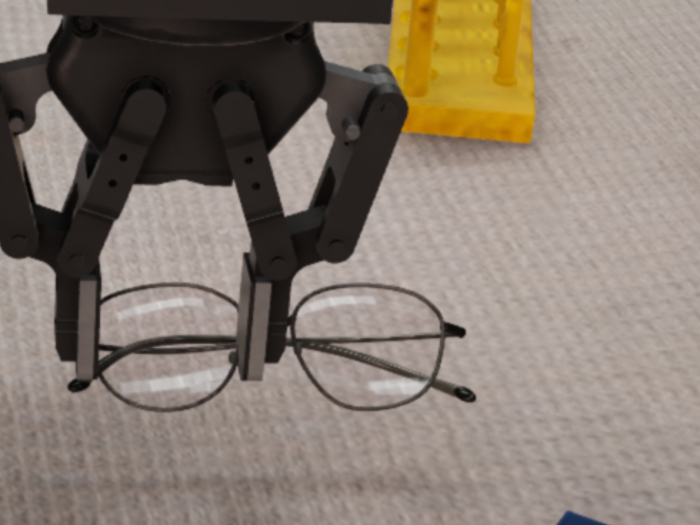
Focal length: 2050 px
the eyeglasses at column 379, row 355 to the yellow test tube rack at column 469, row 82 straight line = 0.284 m
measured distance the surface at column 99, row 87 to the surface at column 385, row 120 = 0.088 m
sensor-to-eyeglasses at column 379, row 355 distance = 0.677 m
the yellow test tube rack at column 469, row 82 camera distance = 0.934 m
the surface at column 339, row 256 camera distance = 0.642 m
